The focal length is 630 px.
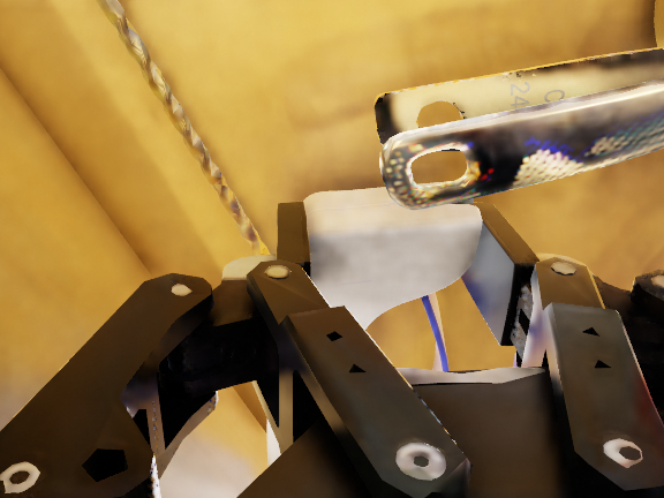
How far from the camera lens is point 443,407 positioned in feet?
0.312

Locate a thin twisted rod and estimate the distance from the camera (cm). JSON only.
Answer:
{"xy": [158, 87], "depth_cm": 16.1}

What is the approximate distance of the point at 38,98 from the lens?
0.540 ft

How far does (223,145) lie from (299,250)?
0.178 ft

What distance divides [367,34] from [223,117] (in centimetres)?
4.4

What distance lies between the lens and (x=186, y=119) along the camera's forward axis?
16.7 centimetres

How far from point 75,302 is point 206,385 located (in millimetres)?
56

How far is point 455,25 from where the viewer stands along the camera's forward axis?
0.163 m

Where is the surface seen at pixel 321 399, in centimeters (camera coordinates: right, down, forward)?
(-0.2, 2.1, 8.8)

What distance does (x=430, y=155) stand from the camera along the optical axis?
0.607 ft

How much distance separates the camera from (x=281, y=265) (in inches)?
4.95

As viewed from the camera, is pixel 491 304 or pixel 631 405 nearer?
pixel 631 405

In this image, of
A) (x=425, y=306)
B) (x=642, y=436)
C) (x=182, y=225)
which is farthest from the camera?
(x=182, y=225)

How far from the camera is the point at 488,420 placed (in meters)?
0.092

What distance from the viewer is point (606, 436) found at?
0.264ft

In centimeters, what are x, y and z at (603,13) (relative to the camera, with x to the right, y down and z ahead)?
(6.9, -6.0, 16.4)

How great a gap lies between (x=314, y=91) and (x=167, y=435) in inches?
3.86

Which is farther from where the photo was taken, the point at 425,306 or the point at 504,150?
the point at 425,306
